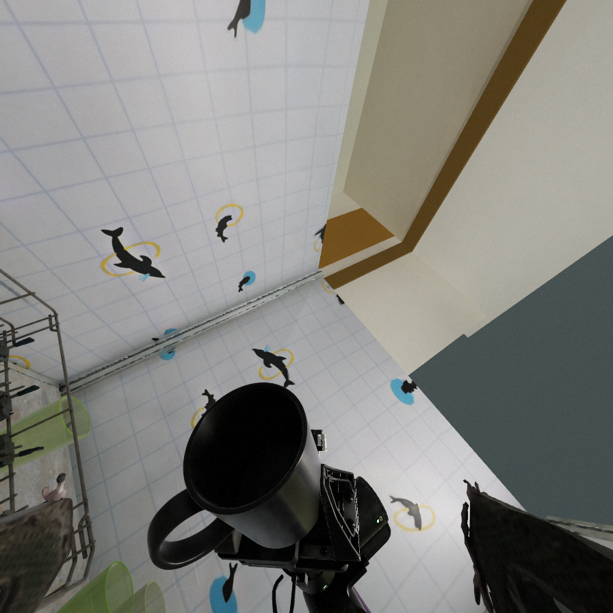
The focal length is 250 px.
<question>Is the black mug located at (243, 445) farther from the camera than the grey wire dish rack located at (5, 440), or is it the other way around?</question>
<answer>The grey wire dish rack</answer>
<question>What is the Euclidean distance between the grey wire dish rack located at (5, 440) and the black mug located at (243, 445)?</question>
<answer>426 mm</answer>
<question>Between pixel (163, 123) and pixel (178, 276), which is nearer the lens?</question>
<answer>Pixel (163, 123)</answer>
